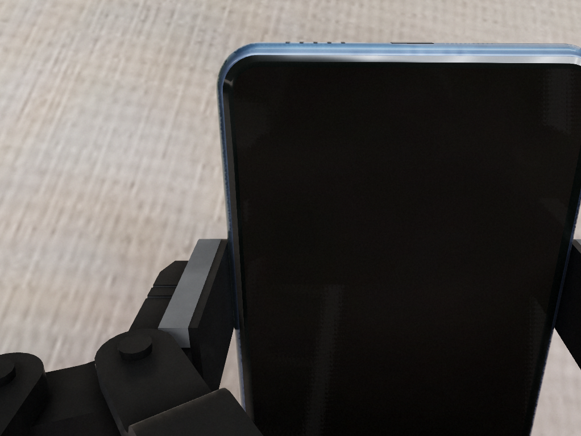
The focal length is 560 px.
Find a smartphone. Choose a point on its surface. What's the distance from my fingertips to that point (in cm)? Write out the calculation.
Where the fingertips would meet: at (392, 270), depth ≈ 13.3 cm
Smartphone: at (368, 328), depth ≈ 12.8 cm
Ahead = object depth − fingertip depth = 12.8 − 13.3 = -0.5 cm
Right of the fingertips ≈ -0.6 cm
Down from the fingertips ≈ 1.3 cm
Straight-line distance = √(ahead² + right² + down²) = √((-0.5)² + (-0.6)² + 1.3²) = 1.5 cm
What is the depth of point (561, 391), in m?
0.308
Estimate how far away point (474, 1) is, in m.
0.429
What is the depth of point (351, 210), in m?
0.115
